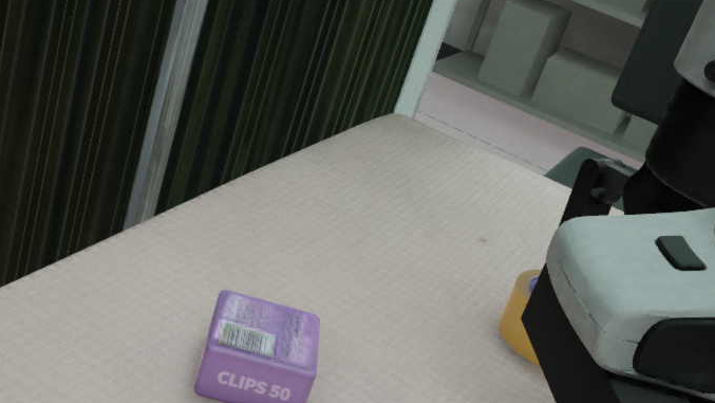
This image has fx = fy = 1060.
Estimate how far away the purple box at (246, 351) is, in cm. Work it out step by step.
Physical size ≈ 6.7 cm
Endpoints: (206, 340), (316, 370)
Size in pixels = √((316 − 206)² + (370 − 340)²) = 114 px
Distance = focal length × physical size ÷ size in pixels = 1060 × 6.7 ÷ 114 = 62.3 cm
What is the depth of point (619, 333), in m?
0.295
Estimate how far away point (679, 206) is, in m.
0.533
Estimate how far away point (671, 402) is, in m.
0.302
